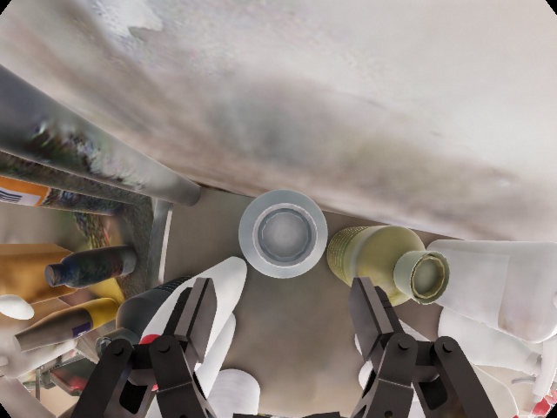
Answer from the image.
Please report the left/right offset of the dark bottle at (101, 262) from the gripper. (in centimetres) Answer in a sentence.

The lateral move that lines the hand up with the dark bottle at (101, 262) is 25.8 cm to the left.

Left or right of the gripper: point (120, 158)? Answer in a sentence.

For alignment with point (120, 158), the direction of travel is left.

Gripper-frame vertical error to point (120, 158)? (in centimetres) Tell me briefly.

Shift 5.6 cm up.

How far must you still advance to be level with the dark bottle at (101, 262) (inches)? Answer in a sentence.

The approach-axis offset between the TCP and the dark bottle at (101, 262) is 4.8 in.

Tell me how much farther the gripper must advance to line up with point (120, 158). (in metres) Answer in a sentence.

Moving straight along its axis, the tool tip reaches the level of point (120, 158) after 0.075 m.

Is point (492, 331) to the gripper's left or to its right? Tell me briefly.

Point (492, 331) is positioned to the gripper's right.

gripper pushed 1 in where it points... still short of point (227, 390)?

yes

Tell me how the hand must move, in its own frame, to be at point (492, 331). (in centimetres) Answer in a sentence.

Go 32.1 cm to the right, 17.3 cm down and 3.1 cm forward.

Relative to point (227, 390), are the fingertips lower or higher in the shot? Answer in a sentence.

The fingertips are higher in the shot.

